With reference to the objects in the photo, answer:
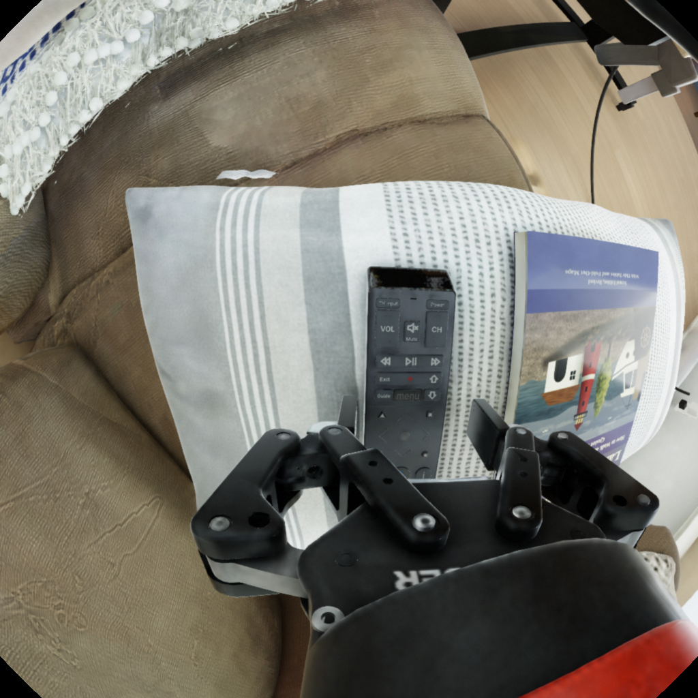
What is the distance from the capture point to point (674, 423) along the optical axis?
71.3 centimetres

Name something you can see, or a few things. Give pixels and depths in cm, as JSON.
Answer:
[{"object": "black remote", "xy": [399, 397], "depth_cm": 16.2}]

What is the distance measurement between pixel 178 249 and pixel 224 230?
36 millimetres

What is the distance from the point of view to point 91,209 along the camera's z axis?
26.5 centimetres

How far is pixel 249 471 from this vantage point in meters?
0.088

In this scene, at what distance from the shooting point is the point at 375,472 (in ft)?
0.279

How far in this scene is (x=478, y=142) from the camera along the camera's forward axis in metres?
0.279

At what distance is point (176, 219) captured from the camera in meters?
0.176

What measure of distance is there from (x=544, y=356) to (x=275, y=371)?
15.8 centimetres

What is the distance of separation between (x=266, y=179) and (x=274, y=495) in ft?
0.976

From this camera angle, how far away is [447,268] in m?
0.166

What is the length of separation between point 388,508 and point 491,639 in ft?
0.160

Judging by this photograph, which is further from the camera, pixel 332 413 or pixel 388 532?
pixel 332 413

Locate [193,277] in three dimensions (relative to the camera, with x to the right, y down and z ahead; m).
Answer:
(-0.095, -0.043, 0.176)

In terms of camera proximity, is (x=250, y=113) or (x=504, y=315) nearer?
(x=504, y=315)

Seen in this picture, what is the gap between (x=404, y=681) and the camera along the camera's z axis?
22 millimetres

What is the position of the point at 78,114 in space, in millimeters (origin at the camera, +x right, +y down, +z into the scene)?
(-252, -218, 162)

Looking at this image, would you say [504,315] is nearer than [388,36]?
Yes
